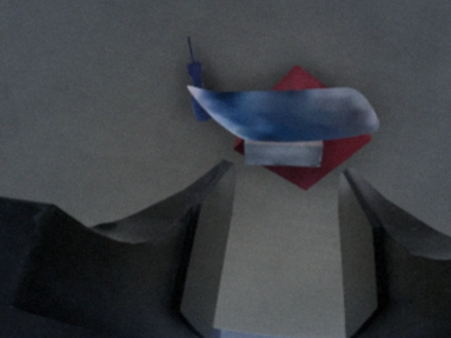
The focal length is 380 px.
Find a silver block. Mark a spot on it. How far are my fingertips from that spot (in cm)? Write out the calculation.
Where the fingertips would meet: pixel (286, 162), depth ~ 14.3 cm
Silver block: pixel (276, 154), depth ~ 14.8 cm
Forward = object depth - fingertip depth = 14.8 - 14.3 = 0.5 cm
Right of the fingertips ~ -0.4 cm
Down from the fingertips ~ -0.3 cm
Distance = sqrt(forward**2 + right**2 + down**2) = sqrt(0.5**2 + (-0.4)**2 + (-0.3)**2) = 0.7 cm
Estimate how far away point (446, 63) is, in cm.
14.6
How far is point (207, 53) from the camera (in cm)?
14.7
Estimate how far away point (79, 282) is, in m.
0.040
